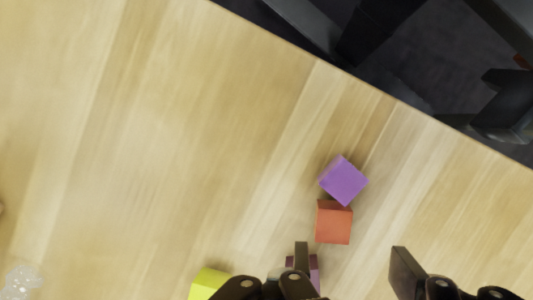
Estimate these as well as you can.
- Is the purple cube at (350, 183) higher or lower than the gripper's aim point in the wrist camera, and by what distance?
- 3.3 centimeters up.
- How far away along the pointing direction is the red cube at (335, 231) from the gripper fingertips?
- 4.6 centimeters.
- Move the jaws to point at pixel (317, 85): how far each way?
- 1.4 centimeters to the left / 10.0 centimeters up.
- Please state the horizontal and vertical adjustment that aligns the gripper's axis with pixel (117, 40).
- 15.6 centimeters to the left / 13.0 centimeters up.
- Left/right offset of the purple cube at (350, 183) with respect to the end effector?
- 0.8 centimeters to the right.
